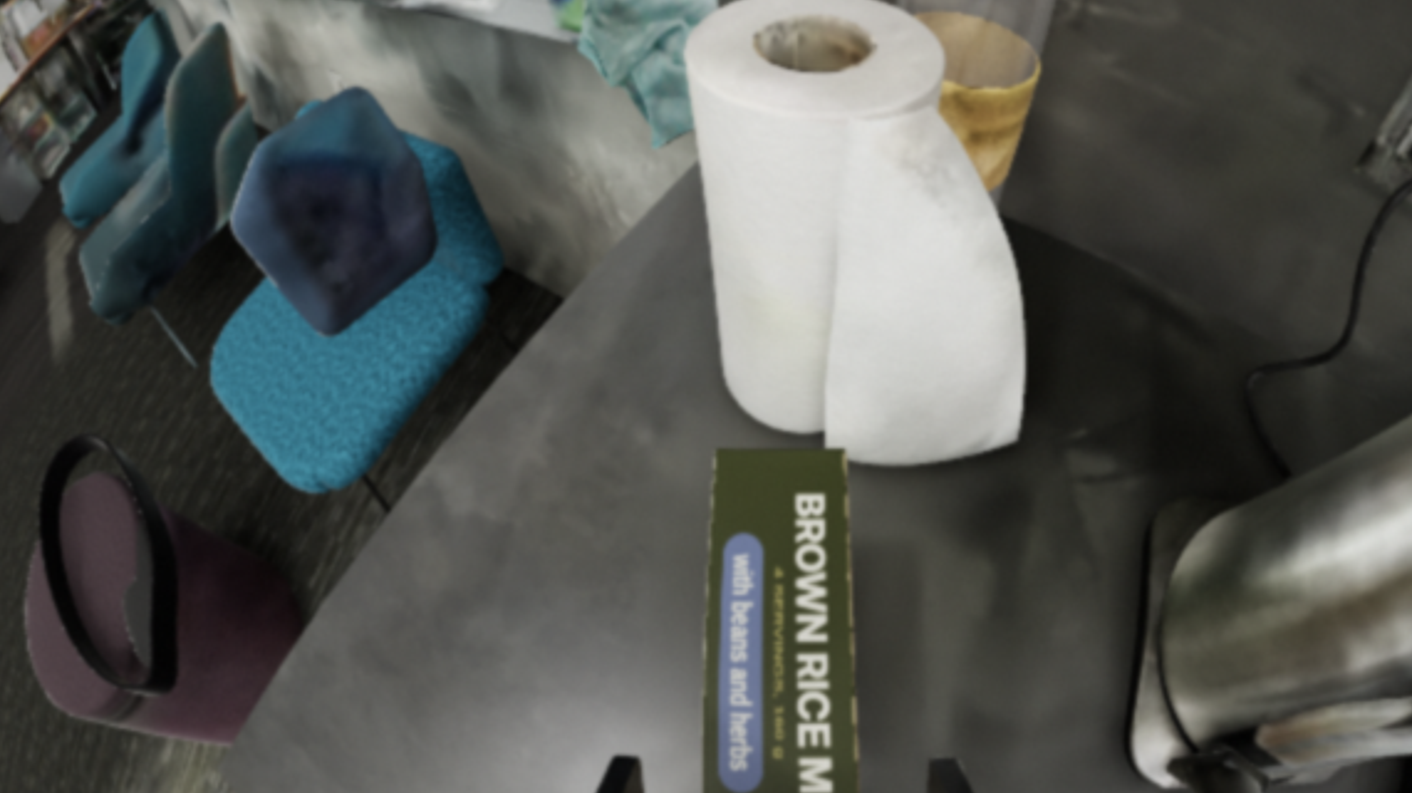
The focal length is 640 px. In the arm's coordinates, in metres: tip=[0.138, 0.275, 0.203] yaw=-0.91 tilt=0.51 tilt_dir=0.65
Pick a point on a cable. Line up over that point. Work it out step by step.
Cable: pixel (1254, 420)
Going straight down, the gripper lands at: (786, 751)
Offset right in the picture ≈ 0.306 m
Offset up in the picture ≈ 0.161 m
Picture right, in the arm's axes = (cos(yaw), sin(yaw)) = (cos(-0.91), sin(-0.91)) = (0.614, -0.790)
Picture up, in the arm's axes = (-sin(yaw), cos(yaw)) = (0.790, 0.614)
Move = offset right × picture right + offset up × picture up = 0.306 × (0.614, -0.790) + 0.161 × (0.790, 0.614) = (0.315, -0.143) m
Goal = tip + move = (0.138, 0.275) + (0.315, -0.143) = (0.453, 0.132) m
Distance to move = √(0.315² + (-0.143)²) = 0.346 m
Lined up before the move (within 0.02 m)? 0.346 ≥ 0.02, so no
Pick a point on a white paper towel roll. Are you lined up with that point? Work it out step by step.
White paper towel roll: pixel (796, 107)
Going straight down, the gripper lands at: (786, 751)
Offset right in the picture ≈ 0.003 m
Offset up in the picture ≈ 0.173 m
Picture right, in the arm's axes = (cos(yaw), sin(yaw)) = (cos(-0.91), sin(-0.91)) = (0.614, -0.790)
Picture up, in the arm's axes = (-sin(yaw), cos(yaw)) = (0.790, 0.614)
Move = offset right × picture right + offset up × picture up = 0.003 × (0.614, -0.790) + 0.173 × (0.790, 0.614) = (0.139, 0.104) m
Goal = tip + move = (0.138, 0.275) + (0.139, 0.104) = (0.277, 0.379) m
Distance to move = √(0.139² + 0.104²) = 0.174 m
Lined up (within 0.02 m)? 0.174 ≥ 0.02, so no
